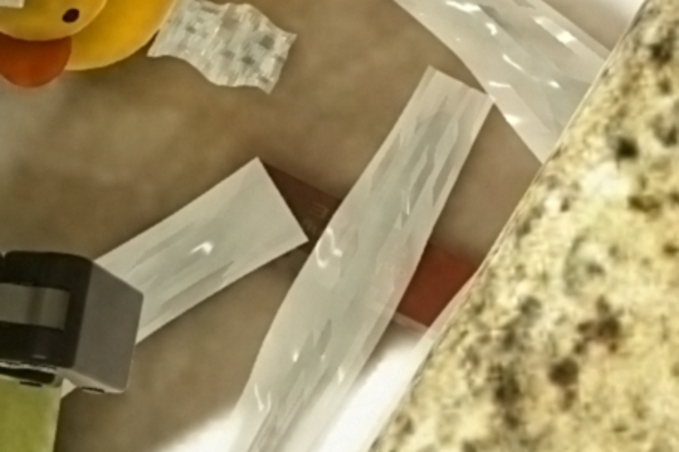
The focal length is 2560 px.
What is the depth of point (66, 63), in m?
0.702
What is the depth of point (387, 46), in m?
0.751
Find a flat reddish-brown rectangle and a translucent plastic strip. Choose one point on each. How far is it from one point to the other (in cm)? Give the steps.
Flat reddish-brown rectangle: pixel (442, 275), depth ≈ 73.4 cm
Translucent plastic strip: pixel (287, 421), depth ≈ 72.2 cm
Offset across the image ≈ 5.9 cm
Depth offset = 73.4 − 72.2 = 1.2 cm
Distance = √(offset across the image² + depth offset²) = √(5.9² + 1.2²) = 6.0 cm
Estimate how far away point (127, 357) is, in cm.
65.4
